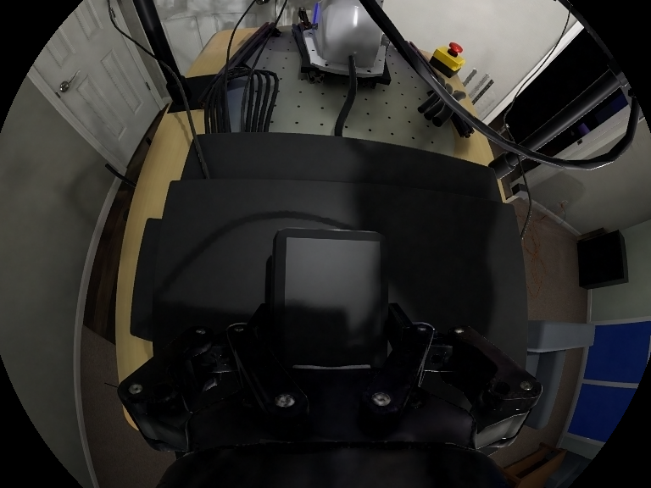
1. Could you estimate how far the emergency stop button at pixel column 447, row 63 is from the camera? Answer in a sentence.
Looking through the camera, the emergency stop button at pixel column 447, row 63 is about 17 inches away.
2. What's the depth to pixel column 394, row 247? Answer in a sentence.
Pixel column 394, row 247 sits 8 inches from the camera.
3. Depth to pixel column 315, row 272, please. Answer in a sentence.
In this image, the depth of pixel column 315, row 272 is roughly 5 inches.
